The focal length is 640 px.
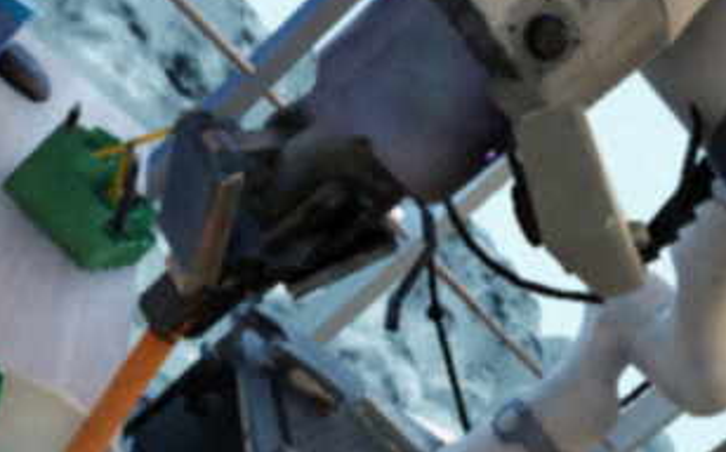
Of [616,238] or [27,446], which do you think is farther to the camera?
[27,446]

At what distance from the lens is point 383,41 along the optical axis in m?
0.226

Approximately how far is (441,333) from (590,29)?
103.3cm

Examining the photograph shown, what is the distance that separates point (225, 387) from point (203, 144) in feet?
2.157

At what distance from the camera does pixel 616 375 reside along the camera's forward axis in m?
0.819

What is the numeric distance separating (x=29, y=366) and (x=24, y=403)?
7.81 inches

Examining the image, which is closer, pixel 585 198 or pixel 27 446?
pixel 585 198

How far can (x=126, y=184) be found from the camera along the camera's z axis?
0.650m

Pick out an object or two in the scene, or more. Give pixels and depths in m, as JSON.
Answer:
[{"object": "black mouse", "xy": [29, 74], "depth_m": 0.886}, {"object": "orange crayon", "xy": [121, 406], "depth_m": 0.293}, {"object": "green pen organizer", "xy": [64, 180], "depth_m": 0.654}]

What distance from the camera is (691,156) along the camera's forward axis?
0.277 m

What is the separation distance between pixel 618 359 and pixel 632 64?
2.220 feet

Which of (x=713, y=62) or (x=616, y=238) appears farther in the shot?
(x=713, y=62)

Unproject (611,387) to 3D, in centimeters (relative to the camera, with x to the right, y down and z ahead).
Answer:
(32.1, 20.7, 78.1)

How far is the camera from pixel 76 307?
1.963ft

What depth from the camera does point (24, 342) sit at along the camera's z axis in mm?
507

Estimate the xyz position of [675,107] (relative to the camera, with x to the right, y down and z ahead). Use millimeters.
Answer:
(144, -54, 293)

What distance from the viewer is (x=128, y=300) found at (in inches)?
26.80

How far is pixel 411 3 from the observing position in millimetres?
224
